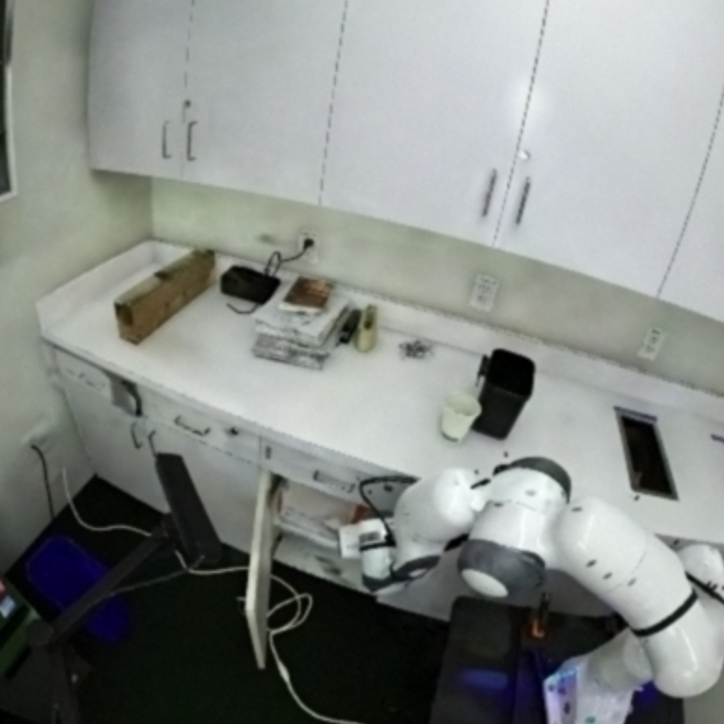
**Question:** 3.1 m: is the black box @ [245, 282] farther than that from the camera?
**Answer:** No

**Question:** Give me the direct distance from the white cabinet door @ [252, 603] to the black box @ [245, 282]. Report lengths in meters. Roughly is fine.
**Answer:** 1.02

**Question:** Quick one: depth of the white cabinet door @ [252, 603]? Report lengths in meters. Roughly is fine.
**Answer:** 0.87

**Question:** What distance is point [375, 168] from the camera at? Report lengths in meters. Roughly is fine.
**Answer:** 0.94

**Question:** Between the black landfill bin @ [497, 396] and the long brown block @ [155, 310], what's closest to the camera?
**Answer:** black landfill bin

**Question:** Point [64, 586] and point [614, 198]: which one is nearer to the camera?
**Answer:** point [614, 198]

